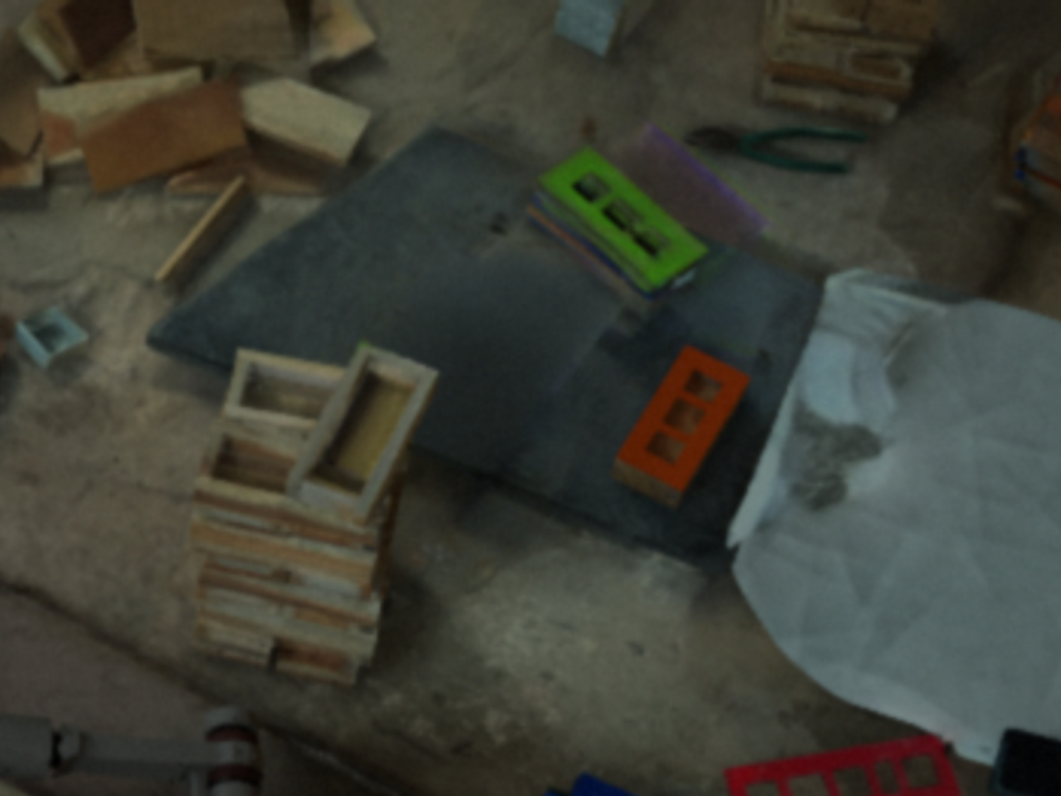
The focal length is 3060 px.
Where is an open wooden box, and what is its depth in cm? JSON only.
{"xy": [363, 429], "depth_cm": 293.6}
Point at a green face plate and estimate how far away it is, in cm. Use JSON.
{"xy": [621, 241], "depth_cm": 345.7}
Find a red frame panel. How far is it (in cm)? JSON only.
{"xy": [794, 764], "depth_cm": 323.8}
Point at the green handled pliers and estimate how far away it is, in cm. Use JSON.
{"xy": [703, 135], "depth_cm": 367.7}
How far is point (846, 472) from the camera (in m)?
3.426
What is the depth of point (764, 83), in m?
3.750
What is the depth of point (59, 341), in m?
3.327
